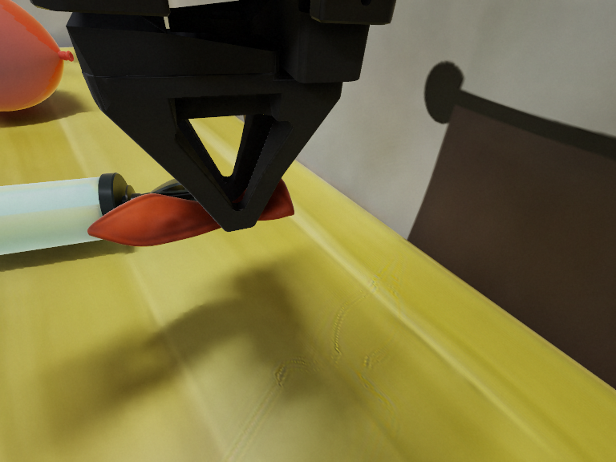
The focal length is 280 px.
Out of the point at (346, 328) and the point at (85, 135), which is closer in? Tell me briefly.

Going with the point at (346, 328).

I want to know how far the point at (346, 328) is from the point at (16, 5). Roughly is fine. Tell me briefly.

Roughly 49 cm.

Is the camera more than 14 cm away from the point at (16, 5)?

yes

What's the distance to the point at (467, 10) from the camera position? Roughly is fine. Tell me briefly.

Estimated at 16 cm.

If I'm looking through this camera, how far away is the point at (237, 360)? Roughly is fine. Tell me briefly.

About 18 cm.

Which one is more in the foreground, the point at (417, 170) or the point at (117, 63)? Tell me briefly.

That would be the point at (117, 63).

